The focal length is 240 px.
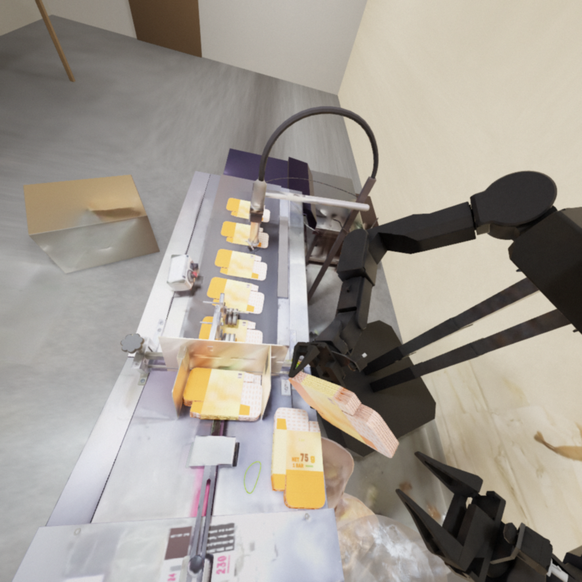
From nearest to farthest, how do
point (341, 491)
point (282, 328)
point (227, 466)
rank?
1. point (227, 466)
2. point (282, 328)
3. point (341, 491)

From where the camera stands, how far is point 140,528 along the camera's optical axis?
0.444 m

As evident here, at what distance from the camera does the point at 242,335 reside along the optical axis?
78.3 centimetres

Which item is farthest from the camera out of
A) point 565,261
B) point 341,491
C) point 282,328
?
point 341,491

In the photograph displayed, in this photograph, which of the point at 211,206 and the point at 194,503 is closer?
the point at 194,503

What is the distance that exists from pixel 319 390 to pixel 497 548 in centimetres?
26.8

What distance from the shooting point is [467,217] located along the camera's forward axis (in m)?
0.565

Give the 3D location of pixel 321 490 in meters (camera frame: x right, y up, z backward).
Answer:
(0.068, -0.450, -0.536)

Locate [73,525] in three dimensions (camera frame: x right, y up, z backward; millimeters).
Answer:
(-394, -424, -430)

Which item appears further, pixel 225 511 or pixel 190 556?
pixel 225 511

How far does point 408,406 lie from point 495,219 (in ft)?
3.679

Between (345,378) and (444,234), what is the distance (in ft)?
3.089

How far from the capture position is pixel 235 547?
45.2 cm

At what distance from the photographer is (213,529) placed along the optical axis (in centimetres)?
46.3

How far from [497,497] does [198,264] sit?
2.731 ft

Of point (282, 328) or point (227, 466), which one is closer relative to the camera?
point (227, 466)

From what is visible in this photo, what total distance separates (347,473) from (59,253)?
188.6 cm

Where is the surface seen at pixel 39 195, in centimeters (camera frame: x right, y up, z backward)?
(-145.7, 55.5, -137.8)

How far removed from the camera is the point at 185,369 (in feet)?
1.981

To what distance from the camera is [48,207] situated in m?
1.348

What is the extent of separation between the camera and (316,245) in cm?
178.6

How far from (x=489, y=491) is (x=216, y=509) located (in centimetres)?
49.4

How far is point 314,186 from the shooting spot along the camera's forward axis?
1.860 m
